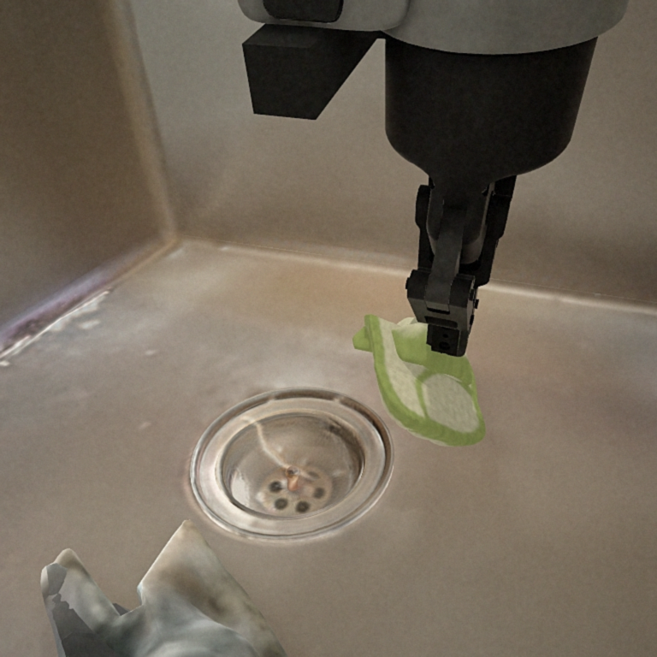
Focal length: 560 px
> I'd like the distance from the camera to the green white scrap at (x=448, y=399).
Approx. 32 cm.
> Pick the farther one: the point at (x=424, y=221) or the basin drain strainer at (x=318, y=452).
The basin drain strainer at (x=318, y=452).
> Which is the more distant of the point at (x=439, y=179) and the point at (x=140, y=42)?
The point at (x=140, y=42).
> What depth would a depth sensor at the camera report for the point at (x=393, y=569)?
Approx. 26 cm.
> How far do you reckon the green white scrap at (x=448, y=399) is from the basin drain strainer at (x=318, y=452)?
Approx. 10 cm.
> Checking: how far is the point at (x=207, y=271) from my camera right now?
Approx. 50 cm.
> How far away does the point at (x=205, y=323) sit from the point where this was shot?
Approx. 44 cm.
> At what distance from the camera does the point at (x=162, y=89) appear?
Approx. 48 cm.
